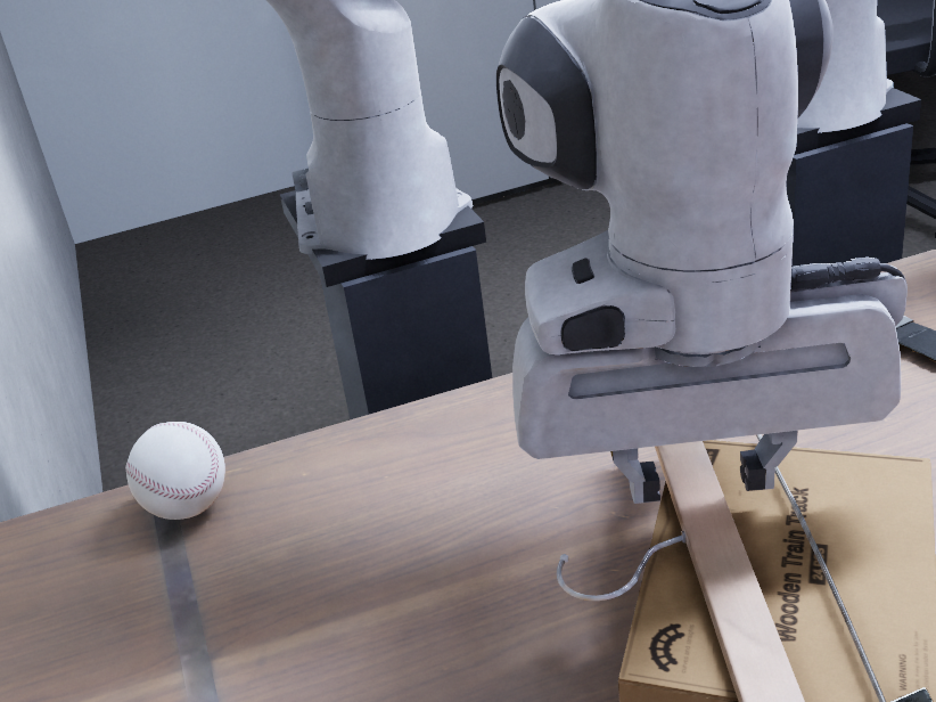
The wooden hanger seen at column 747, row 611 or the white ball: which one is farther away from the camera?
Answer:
the white ball
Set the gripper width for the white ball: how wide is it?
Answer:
71 mm
